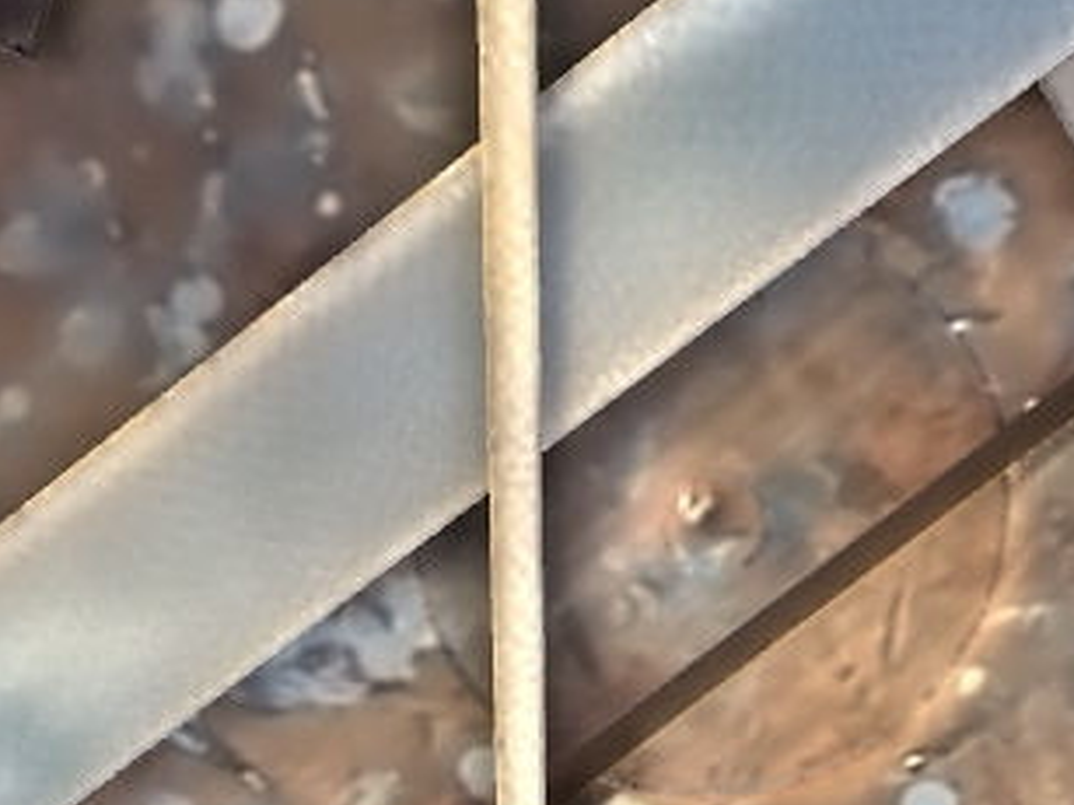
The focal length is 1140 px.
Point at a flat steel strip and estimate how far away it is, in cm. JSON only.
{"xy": [96, 635], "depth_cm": 17.8}
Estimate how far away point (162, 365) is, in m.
0.17
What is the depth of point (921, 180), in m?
0.17
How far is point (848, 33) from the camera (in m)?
0.16
